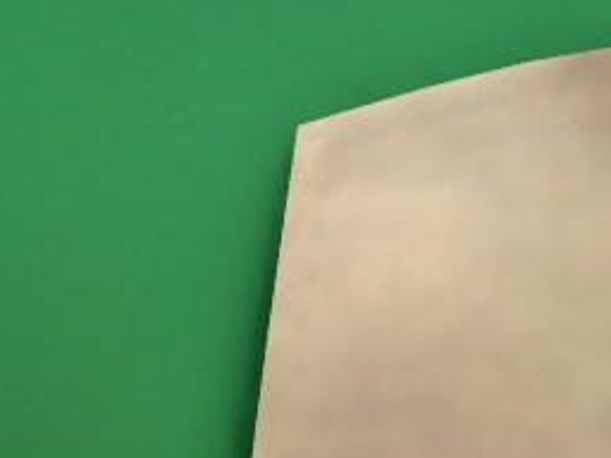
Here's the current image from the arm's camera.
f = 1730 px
> So how far away from us is pixel (352, 227) in this picture? Use metres. Number only.
0.151
> What's the depth to pixel (344, 261)? Use metres. Number only.
0.150
> What's the distance from my viewpoint to pixel (153, 354)? Use metres. Number only.
0.153
> how far away is pixel (602, 394) from the camera in this shot
Use metres. Number only.
0.146
